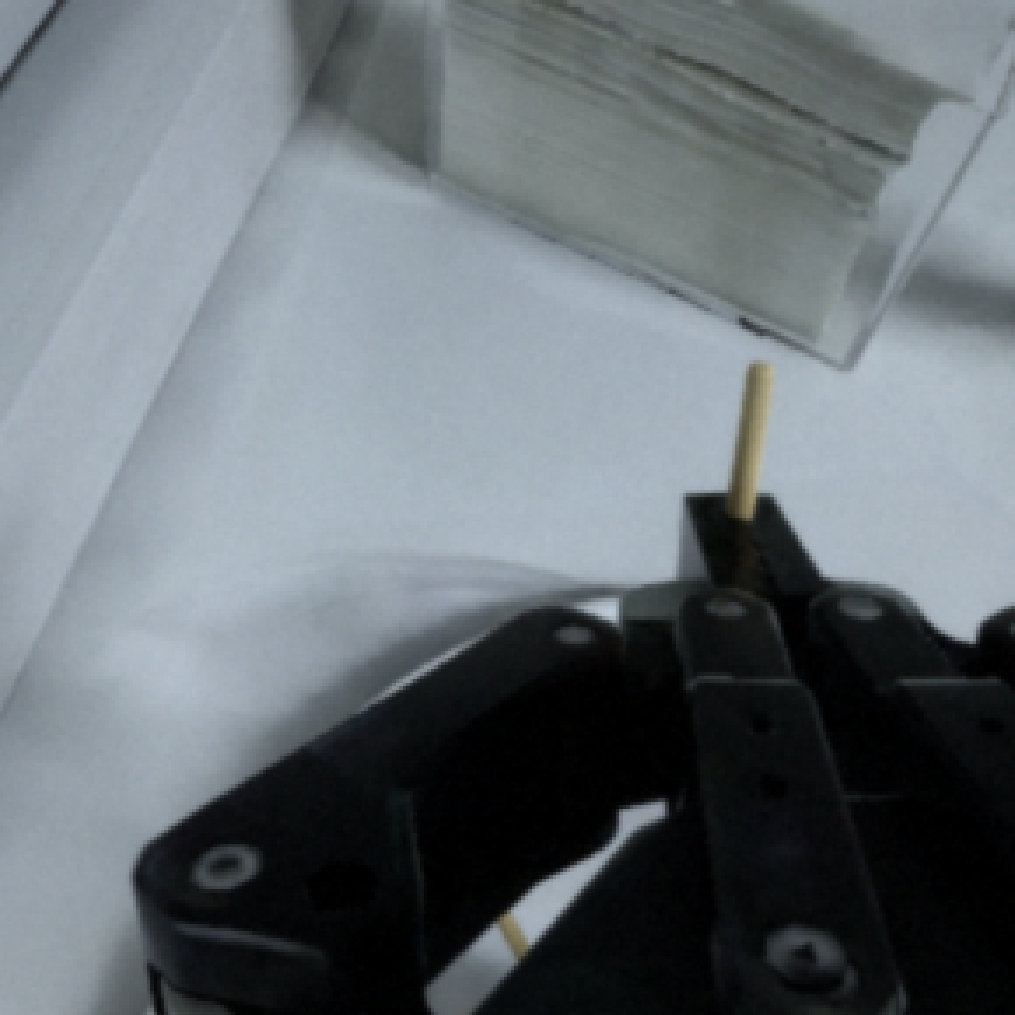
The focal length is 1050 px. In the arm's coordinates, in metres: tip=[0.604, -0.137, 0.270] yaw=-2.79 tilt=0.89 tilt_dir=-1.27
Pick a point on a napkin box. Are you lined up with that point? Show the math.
Napkin box: at (908, 145)
Going straight down, the gripper lands at: (556, 856)
Error right in the picture: about 0.141 m
Error up in the picture: about 0.272 m
Picture right, in the arm's axes = (cos(yaw), sin(yaw)) = (cos(-2.79), sin(-2.79)) = (-0.939, -0.344)
Picture up, in the arm's axes = (-sin(yaw), cos(yaw)) = (0.344, -0.939)
Move = error right * picture right + error up * picture up = 0.141 * (-0.939, -0.344) + 0.272 * (0.344, -0.939) = (-0.039, -0.304) m
Target = tip + move = (0.604, -0.137) + (-0.039, -0.304) = (0.565, -0.441) m
Distance to move = sqrt((-0.039)^2 + (-0.304)^2) = 0.306 m
Lined up (within 0.02 m)? 0.306 >= 0.02, so no
